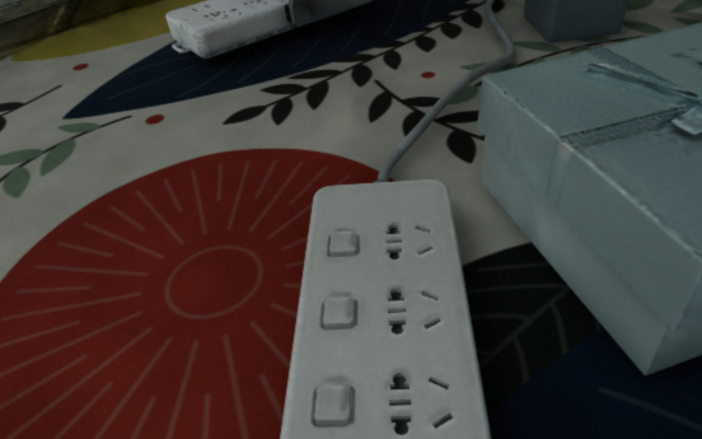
The gift box lid at (672, 113) sits deeper in the scene than the spot at pixel (650, 295), by 3.7cm.
The extra depth of the spot at pixel (122, 1) over the spot at pixel (5, 276) is 32.4cm.
Between the white power strip at (254, 10) and the power strip cable at (436, 107), the one closer to the camera is the power strip cable.
